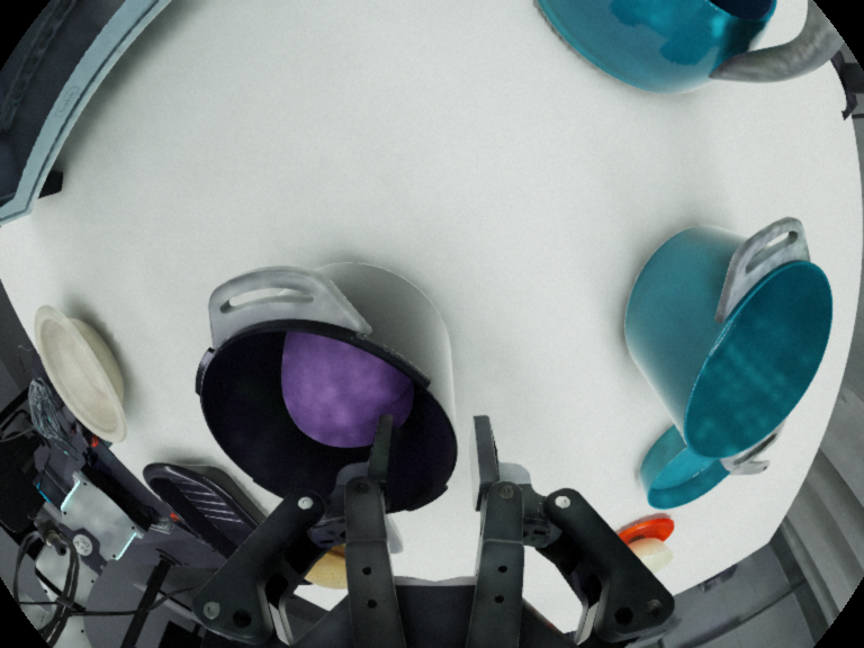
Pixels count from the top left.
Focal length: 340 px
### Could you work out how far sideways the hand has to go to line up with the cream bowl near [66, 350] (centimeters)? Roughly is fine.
Left 40 centimeters.

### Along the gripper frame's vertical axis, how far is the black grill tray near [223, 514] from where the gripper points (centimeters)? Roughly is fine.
Down 25 centimeters.

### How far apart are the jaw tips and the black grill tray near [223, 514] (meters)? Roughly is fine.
Around 0.37 meters.

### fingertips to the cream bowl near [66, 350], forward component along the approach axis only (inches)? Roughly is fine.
Around 3 inches.

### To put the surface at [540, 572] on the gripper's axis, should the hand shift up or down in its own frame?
Down.

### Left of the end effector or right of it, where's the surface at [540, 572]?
Right.

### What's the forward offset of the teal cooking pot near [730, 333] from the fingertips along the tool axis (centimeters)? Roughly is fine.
Around 5 centimeters.

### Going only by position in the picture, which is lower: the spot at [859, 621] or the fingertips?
The spot at [859, 621].

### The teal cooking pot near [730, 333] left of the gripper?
Nope.

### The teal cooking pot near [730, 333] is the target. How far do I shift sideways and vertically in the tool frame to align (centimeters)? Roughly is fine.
Right 21 centimeters, up 2 centimeters.

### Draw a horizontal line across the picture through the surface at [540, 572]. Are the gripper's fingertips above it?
Yep.

